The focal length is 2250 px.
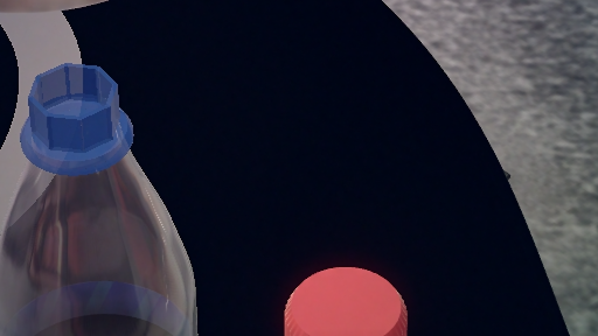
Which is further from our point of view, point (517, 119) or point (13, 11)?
point (517, 119)

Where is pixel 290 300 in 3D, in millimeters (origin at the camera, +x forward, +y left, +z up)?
(557, 2, -33)

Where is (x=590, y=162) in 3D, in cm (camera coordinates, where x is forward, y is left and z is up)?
(150.9, -19.5, 0.4)

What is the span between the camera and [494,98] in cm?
155.8

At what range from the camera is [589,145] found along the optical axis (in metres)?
1.522

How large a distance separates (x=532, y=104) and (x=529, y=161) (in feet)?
0.194

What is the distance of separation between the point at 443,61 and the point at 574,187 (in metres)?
0.154

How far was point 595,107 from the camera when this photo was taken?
1550 mm

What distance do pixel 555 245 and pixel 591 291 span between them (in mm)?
45

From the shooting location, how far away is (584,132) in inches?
60.29

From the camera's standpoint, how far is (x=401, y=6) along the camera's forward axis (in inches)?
64.32

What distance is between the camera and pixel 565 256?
56.80 inches

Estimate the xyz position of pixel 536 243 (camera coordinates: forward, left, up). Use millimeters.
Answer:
(1451, -153, -49)

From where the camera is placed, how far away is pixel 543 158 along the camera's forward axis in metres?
1.512

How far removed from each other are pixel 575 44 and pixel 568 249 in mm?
209

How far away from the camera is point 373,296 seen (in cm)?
55.7

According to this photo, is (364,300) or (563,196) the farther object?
(563,196)

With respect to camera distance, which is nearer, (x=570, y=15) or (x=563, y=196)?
(x=563, y=196)

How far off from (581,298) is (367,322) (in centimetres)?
88.0

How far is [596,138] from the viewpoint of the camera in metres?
1.527

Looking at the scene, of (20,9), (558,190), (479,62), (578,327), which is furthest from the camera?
(479,62)

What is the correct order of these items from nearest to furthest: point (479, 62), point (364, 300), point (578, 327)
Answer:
1. point (364, 300)
2. point (578, 327)
3. point (479, 62)

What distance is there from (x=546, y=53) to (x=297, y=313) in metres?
1.063
